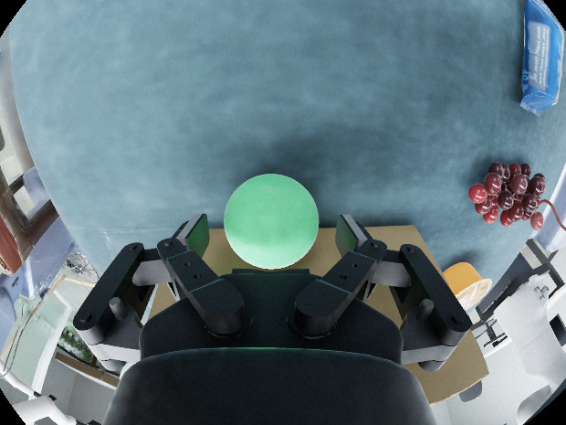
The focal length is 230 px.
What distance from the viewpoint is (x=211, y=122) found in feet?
0.471

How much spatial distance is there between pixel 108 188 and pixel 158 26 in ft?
0.473

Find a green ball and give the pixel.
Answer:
[268, 209]

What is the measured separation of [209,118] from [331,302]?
0.136 metres

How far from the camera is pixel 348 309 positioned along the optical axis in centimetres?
6.8

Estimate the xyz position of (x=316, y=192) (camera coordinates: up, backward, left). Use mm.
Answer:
(16, -180, -26)

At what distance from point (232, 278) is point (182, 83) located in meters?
0.126

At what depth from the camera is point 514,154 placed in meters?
0.154

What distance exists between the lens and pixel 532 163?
0.158 m

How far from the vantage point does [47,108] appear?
11.3 centimetres

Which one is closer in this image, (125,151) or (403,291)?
(403,291)

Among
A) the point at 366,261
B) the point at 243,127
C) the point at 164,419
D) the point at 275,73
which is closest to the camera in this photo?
the point at 164,419

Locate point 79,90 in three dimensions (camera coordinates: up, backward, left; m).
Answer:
(0.096, -0.112, 0.160)

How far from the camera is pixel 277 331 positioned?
60 mm

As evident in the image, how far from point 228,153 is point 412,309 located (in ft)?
0.477

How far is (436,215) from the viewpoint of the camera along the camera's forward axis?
0.653 ft

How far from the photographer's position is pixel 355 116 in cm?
14.4

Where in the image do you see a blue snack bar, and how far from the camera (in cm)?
[522, 104], 10.6 cm

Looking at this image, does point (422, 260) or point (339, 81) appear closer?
point (422, 260)
